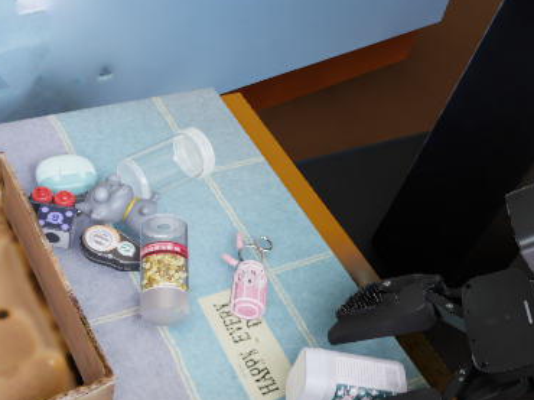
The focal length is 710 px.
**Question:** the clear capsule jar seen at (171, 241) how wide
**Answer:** 4.3 centimeters

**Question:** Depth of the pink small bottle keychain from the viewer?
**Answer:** 63.0 centimeters

